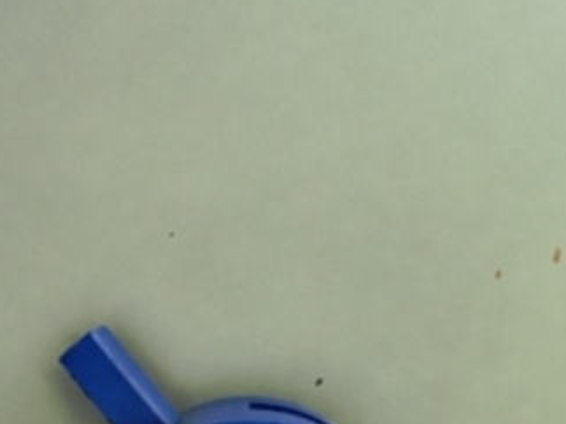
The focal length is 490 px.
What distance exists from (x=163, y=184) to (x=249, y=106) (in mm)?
30

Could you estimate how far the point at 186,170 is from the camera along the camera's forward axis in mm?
120

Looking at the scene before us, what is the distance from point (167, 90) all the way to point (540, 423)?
0.470ft

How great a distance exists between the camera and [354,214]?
0.404ft

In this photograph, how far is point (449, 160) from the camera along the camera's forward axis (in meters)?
0.128

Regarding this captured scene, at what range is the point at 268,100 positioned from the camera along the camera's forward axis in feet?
0.406

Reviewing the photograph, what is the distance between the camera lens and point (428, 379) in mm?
121

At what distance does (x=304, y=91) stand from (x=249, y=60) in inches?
0.65

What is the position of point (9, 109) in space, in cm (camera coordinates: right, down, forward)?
(-7.4, -3.0, 11.6)

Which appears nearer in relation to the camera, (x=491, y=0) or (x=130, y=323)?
(x=130, y=323)

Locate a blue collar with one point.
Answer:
(144,423)

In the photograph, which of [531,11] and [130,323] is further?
[531,11]

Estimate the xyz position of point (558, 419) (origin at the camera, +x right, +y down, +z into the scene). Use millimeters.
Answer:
(87, 61, 124)

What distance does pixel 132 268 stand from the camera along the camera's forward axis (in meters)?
0.116

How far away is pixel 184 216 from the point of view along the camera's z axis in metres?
0.119

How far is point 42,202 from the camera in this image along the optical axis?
0.115 metres
